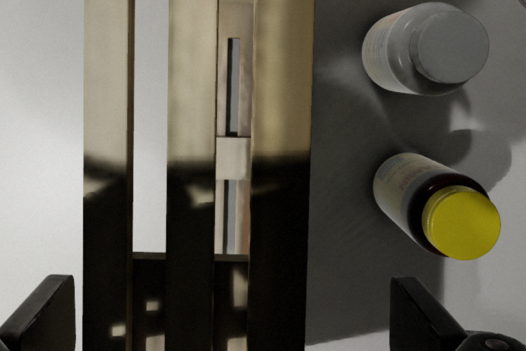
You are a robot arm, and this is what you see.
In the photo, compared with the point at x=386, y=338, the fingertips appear higher.
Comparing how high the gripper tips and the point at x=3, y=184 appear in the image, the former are lower.
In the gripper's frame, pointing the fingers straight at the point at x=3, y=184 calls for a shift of 17.1 cm to the left and 2.1 cm down.
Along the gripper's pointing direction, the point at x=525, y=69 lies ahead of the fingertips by 25.9 cm.
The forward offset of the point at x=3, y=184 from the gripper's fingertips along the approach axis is 25.9 cm.
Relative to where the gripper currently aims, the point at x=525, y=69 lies 21.6 cm to the right and 6.4 cm up.
